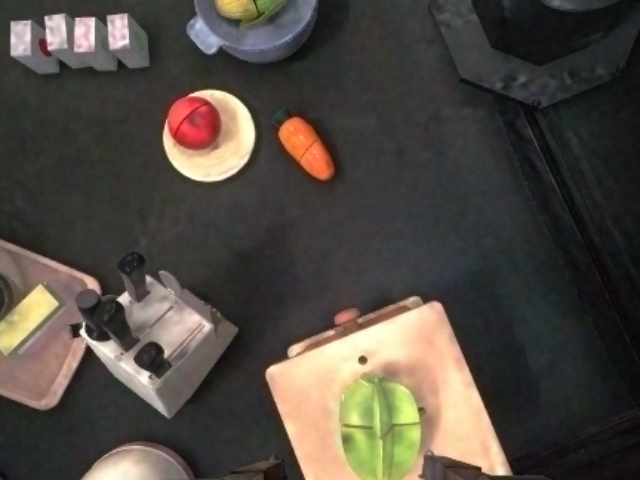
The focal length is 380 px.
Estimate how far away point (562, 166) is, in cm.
38.5
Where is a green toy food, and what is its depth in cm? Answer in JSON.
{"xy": [366, 391], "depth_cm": 25.9}
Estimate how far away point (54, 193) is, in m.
0.421
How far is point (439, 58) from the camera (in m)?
0.413
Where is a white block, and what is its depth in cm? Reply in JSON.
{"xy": [25, 45], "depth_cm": 39.0}
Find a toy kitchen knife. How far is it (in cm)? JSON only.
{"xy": [114, 313], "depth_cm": 24.0}
